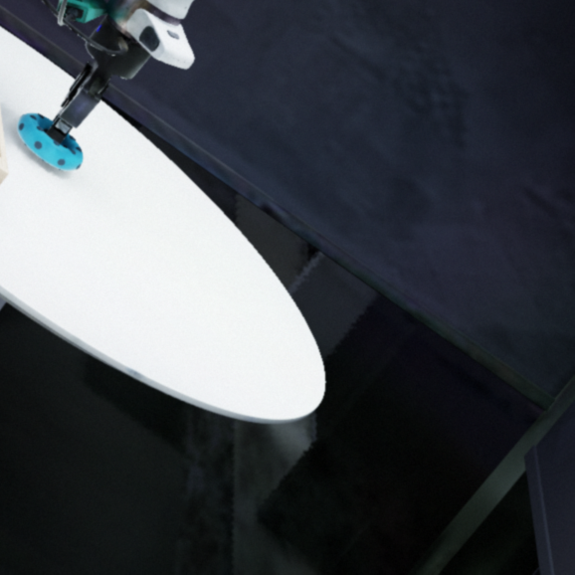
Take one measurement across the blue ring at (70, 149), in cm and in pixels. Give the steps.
Physical span ≈ 9.8 cm
Opposite edges: (19, 118), (80, 166)
Span in pixels = √((80 − 19)² + (166 − 118)²) = 78 px
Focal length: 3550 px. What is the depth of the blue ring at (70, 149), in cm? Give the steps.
Depth = focal length × physical span / span in pixels = 3550 × 9.8 / 78 = 446.0 cm
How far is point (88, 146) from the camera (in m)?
4.629
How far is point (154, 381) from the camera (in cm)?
405.1
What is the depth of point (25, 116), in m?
4.450
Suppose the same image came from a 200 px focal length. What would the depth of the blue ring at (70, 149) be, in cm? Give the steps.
Depth = focal length × physical span / span in pixels = 200 × 9.8 / 78 = 25.1 cm
